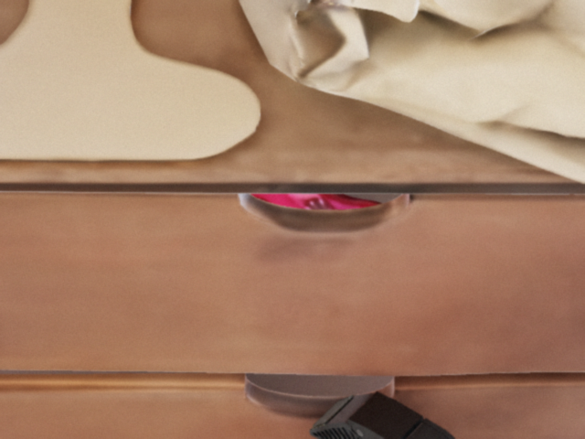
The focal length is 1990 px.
Does the camera see pixel (520, 436) from a shorter distance than pixel (477, 195)? Answer: no
For this image, is pixel (568, 247) less than 0.6 metres away from the camera? Answer: no
Is pixel (395, 356) out past 0.8 metres from the camera? Answer: yes
Compute the depth of pixel (225, 281) in camera coordinates. A rough figure will do. Answer in a sentence. Answer: The photo places pixel (225, 281) at a depth of 1.06 metres.
Is distance camera to pixel (59, 16) smaller than 2 metres? Answer: yes
how far away is pixel (571, 417) from the camera in this shot
A rough figure will do. Answer in a sentence. Answer: The camera sees pixel (571, 417) at a depth of 1.14 metres.
